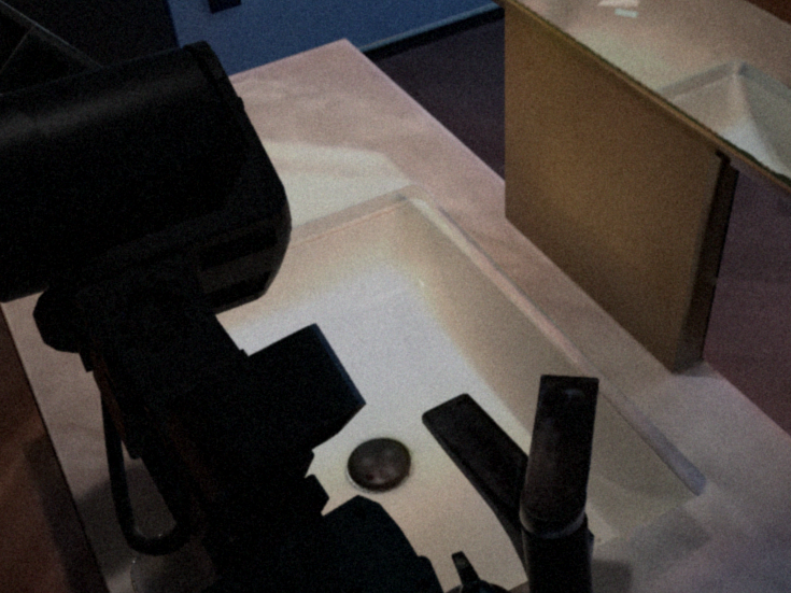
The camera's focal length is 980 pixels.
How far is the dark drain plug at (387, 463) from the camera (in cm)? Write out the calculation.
Real size ≈ 6.7 cm
Edges: (347, 463), (411, 463)
Size in pixels = 411 − 347 = 64 px
Depth = focal length × real size / size in pixels = 980 × 6.7 / 64 = 102.6 cm
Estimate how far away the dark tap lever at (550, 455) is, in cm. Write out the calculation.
Real size ≈ 3.9 cm
Edges: (529, 453), (590, 460)
Size in pixels = √((590 − 529)² + (460 − 453)²) = 61 px
Depth = focal length × real size / size in pixels = 980 × 3.9 / 61 = 62.7 cm
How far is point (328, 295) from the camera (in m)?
1.152
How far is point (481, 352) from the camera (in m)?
1.112
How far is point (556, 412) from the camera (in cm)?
65.5
